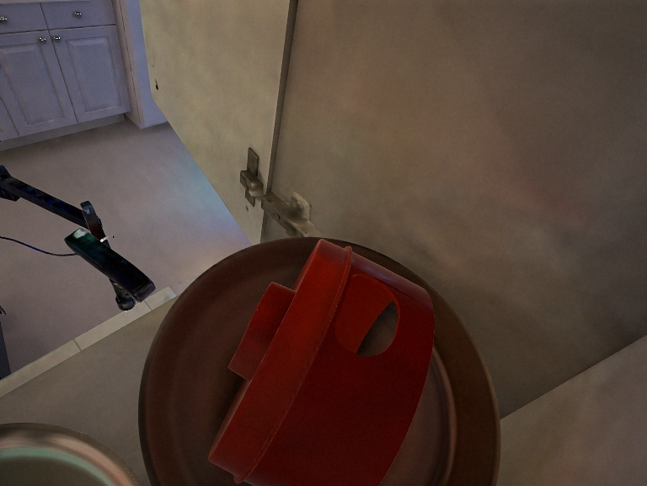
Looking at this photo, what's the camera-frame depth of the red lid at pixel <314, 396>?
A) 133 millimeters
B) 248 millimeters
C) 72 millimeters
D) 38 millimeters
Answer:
A) 133 millimeters
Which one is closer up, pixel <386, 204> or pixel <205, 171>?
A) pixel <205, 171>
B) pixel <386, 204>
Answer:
B) pixel <386, 204>
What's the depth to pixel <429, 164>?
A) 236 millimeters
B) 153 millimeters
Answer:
A) 236 millimeters
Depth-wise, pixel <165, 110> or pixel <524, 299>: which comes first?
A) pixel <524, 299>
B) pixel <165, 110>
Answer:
A) pixel <524, 299>
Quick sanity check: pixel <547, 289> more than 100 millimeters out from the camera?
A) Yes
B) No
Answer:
A) Yes
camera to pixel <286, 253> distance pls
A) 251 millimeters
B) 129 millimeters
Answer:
A) 251 millimeters
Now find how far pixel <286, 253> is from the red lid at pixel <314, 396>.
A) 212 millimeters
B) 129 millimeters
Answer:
B) 129 millimeters
